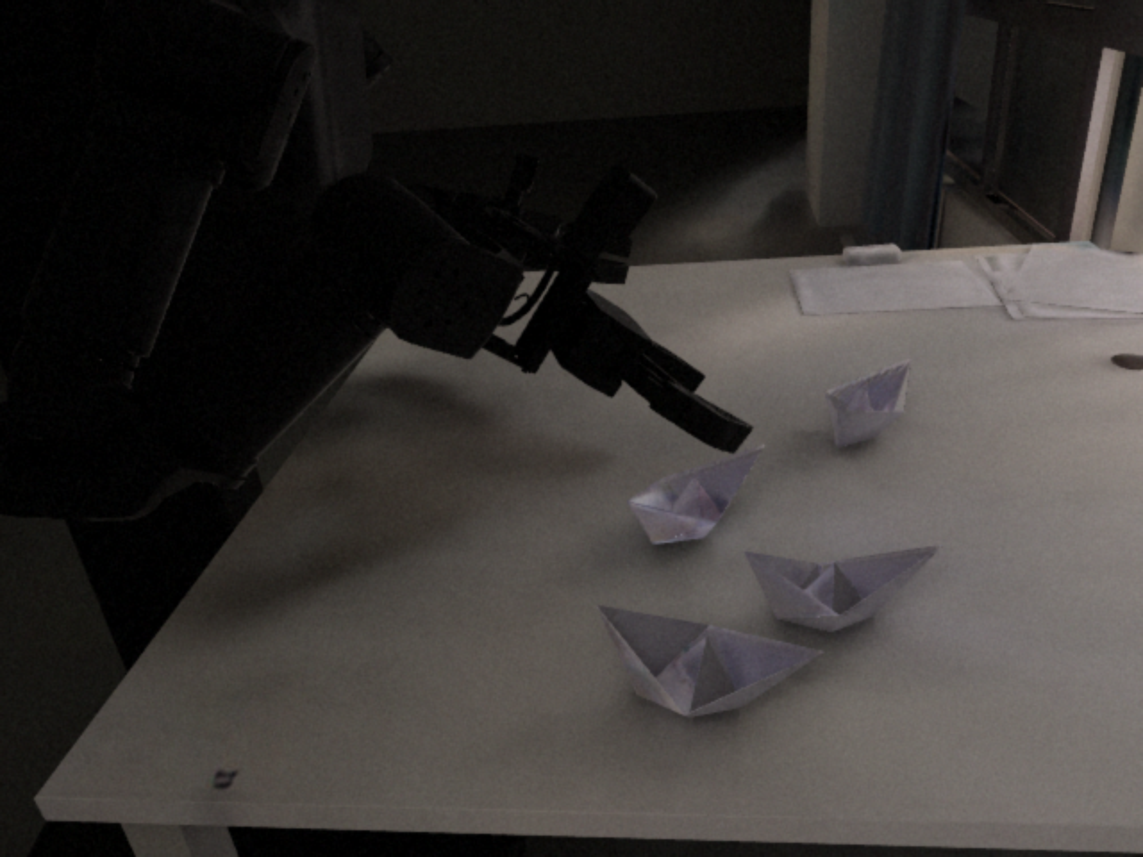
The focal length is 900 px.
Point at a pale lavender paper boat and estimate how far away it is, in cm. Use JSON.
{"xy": [809, 590], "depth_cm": 76.1}
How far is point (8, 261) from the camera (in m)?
0.874
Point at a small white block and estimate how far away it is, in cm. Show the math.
Location: (893, 256)
Endpoints: (843, 257), (899, 252)
Apparent size = sqrt((899 - 843)**2 + (257 - 252)**2) = 56 px
Physical size ~ 9.6 cm
Distance from the camera = focal length * physical size / apparent size = 900 * 9.6 / 56 = 154.3 cm
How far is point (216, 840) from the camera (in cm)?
77.6
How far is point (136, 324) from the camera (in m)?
0.626
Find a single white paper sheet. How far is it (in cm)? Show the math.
Location: (918, 293)
Endpoints: (796, 292), (982, 283)
Apparent size = sqrt((982 - 796)**2 + (292 - 283)**2) = 186 px
Physical size ~ 29.3 cm
Distance from the camera = focal length * physical size / apparent size = 900 * 29.3 / 186 = 141.8 cm
